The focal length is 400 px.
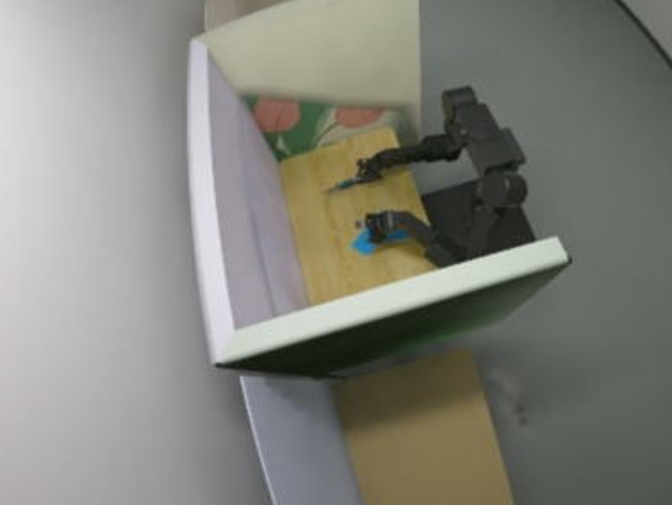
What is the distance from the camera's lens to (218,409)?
104.9 centimetres

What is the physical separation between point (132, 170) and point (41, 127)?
35.2cm

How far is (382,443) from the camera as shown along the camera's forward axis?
1408 mm

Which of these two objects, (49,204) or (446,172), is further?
(446,172)

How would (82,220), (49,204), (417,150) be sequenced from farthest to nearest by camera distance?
(417,150) > (82,220) > (49,204)

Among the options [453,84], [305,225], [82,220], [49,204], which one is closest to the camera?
[49,204]

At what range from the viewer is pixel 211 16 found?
1.320 m

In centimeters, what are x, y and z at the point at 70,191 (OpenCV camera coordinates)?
(-56.7, -14.5, 71.3)

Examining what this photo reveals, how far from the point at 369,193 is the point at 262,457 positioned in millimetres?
1276

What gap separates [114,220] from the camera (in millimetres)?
858

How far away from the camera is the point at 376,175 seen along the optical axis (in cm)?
168.6

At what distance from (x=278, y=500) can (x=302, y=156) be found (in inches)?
61.02

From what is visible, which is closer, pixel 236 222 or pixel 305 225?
pixel 236 222

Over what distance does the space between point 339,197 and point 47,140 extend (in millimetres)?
1289

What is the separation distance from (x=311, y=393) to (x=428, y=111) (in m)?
2.237

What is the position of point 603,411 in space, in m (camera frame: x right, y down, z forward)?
(1.589, 0.918, 1.837)

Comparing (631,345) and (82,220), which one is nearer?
(82,220)

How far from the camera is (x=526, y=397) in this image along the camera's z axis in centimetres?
198.0

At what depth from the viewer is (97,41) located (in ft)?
2.918

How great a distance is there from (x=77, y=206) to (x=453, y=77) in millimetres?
2821

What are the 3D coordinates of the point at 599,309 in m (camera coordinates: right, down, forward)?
(1.622, 0.314, 2.041)

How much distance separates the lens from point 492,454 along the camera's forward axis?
1303mm

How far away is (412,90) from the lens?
1643mm
